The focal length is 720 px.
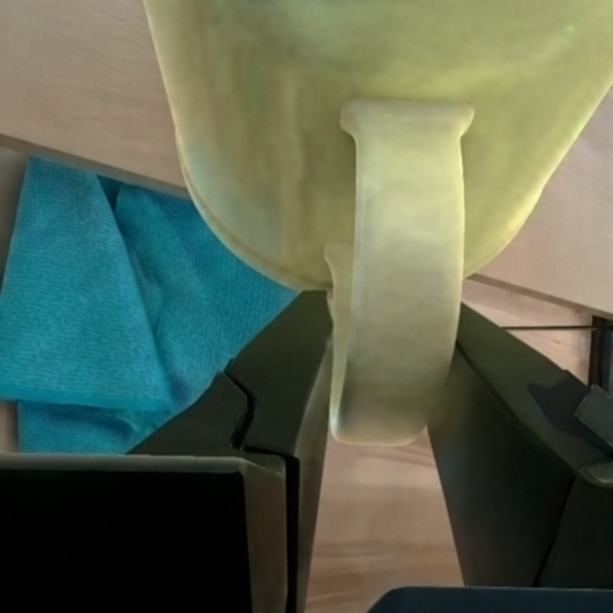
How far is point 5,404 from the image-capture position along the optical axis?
0.315 m

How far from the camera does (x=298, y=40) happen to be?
0.083m

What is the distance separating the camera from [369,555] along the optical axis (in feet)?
1.468

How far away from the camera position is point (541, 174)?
4.83 inches

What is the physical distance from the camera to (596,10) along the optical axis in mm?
82

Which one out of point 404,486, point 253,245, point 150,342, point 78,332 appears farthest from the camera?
point 404,486

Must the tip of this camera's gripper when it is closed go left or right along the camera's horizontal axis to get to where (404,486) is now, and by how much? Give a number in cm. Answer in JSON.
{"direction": "right", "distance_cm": 5.4}

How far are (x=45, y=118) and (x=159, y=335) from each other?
17.7 cm

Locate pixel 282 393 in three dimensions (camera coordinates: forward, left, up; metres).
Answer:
(0.075, 0.003, -0.009)

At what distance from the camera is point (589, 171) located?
1.137 ft

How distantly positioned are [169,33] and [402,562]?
426 mm

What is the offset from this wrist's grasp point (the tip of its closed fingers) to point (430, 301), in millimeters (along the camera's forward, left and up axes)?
(-31, -4, 4)

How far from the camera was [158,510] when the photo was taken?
4.0 centimetres

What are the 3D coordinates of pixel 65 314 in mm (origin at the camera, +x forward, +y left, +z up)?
(290, 98, -3)

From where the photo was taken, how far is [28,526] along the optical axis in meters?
0.040

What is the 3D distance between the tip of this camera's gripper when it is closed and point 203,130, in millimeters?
42

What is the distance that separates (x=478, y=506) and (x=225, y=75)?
64 mm

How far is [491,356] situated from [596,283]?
287 millimetres

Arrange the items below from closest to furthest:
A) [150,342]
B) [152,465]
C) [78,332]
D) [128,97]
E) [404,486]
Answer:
[152,465] < [128,97] < [78,332] < [150,342] < [404,486]

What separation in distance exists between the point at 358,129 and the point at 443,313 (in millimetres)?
25

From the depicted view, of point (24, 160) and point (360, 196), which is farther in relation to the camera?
point (24, 160)

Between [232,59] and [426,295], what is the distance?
0.040 m

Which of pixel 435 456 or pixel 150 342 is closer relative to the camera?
pixel 435 456

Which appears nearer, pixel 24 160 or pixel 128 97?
pixel 128 97

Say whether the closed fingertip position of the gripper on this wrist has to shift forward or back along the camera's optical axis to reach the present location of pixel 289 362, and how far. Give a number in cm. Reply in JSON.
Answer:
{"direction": "back", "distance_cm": 3.3}

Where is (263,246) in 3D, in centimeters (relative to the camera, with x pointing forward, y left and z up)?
(14.3, 0.8, 1.2)

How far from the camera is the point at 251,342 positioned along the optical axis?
0.287 ft
